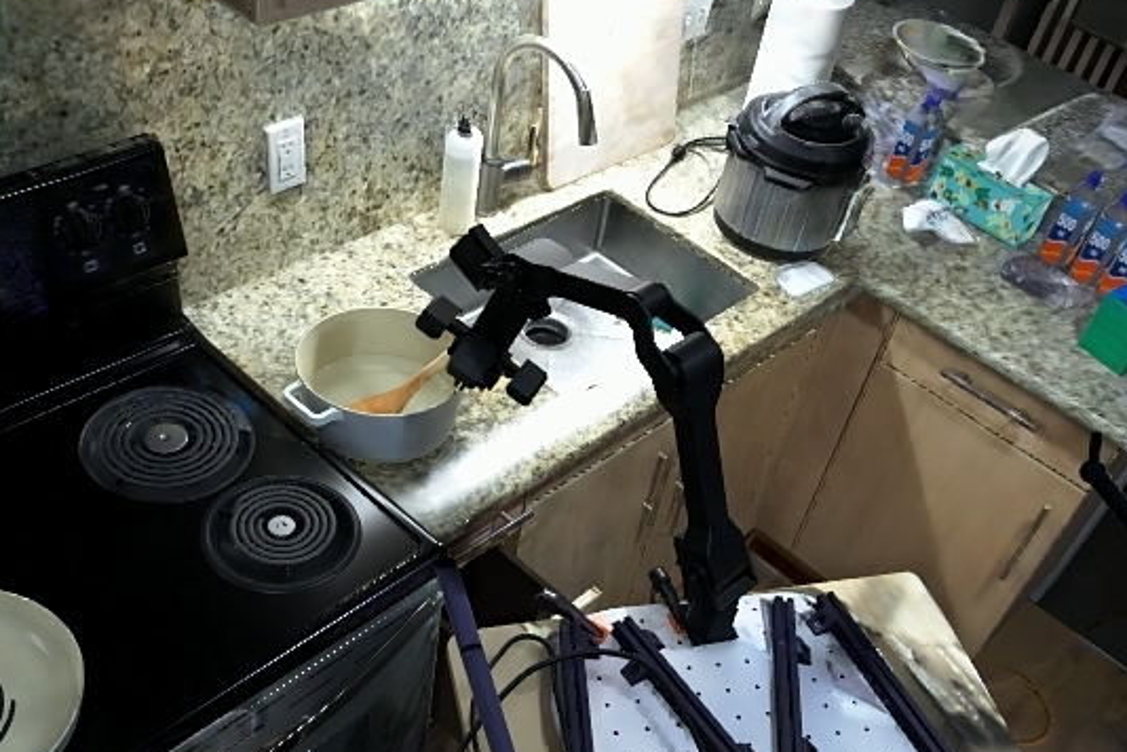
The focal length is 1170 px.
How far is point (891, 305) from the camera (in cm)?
216.4
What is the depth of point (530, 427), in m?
1.77
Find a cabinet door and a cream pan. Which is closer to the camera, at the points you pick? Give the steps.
Cabinet door: pixel (963, 518), depth ≈ 232.5 cm
Cream pan: pixel (24, 638), depth ≈ 131.3 cm
Compare the depths: 131.3 < 232.5
Answer: cream pan
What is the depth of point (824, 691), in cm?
148.4
